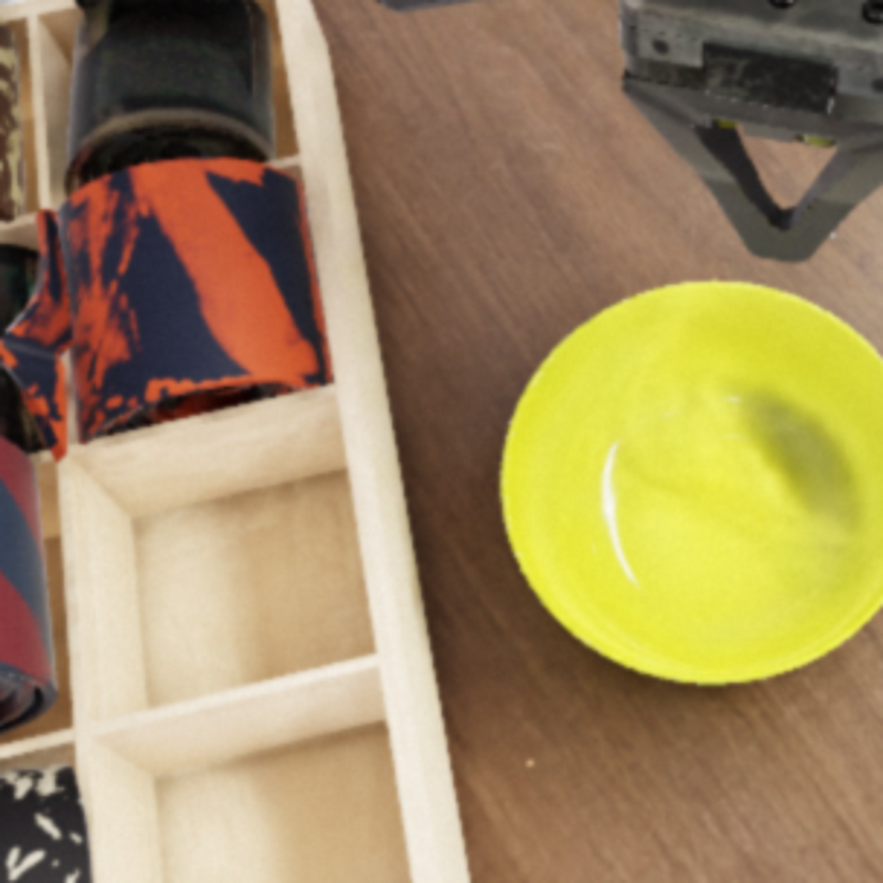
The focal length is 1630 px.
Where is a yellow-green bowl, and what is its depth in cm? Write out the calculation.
Location: (692, 469)
Endpoints: (713, 282), (713, 682)
Size in the image = 682 − 282 = 400 px
Real size ≈ 10.8 cm
Distance = focal length × real size ÷ size in the image = 1630 × 10.8 ÷ 400 = 44.0 cm
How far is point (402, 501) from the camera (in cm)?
47.2
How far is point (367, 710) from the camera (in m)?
0.434
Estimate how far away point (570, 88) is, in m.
0.544
